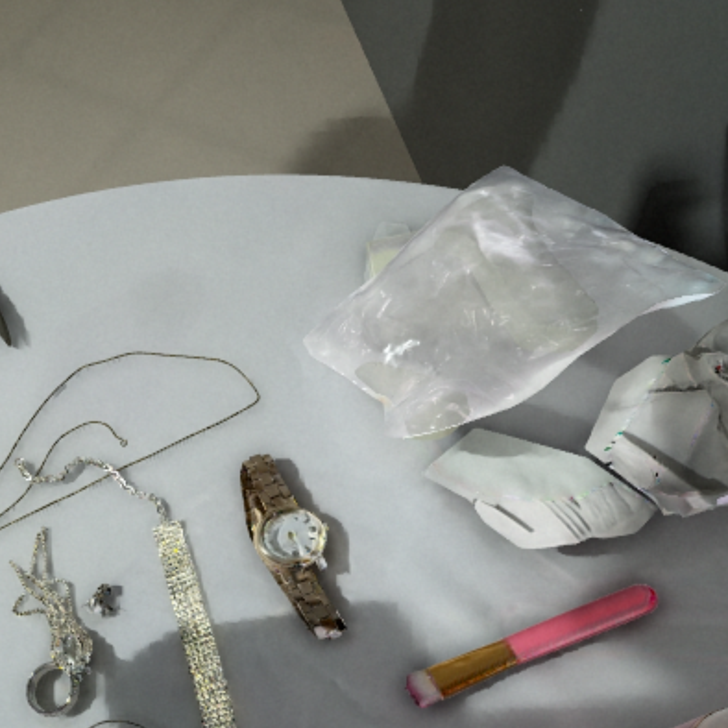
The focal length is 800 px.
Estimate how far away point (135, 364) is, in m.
0.454
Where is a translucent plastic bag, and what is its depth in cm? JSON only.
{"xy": [507, 276], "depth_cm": 37.4}
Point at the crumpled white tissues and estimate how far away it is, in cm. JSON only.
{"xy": [671, 412], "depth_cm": 34.4}
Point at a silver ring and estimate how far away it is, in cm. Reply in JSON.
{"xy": [30, 697], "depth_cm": 36.7}
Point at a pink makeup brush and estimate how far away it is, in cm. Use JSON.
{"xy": [562, 630], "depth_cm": 34.4}
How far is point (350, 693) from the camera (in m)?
0.356
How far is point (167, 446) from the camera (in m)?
0.427
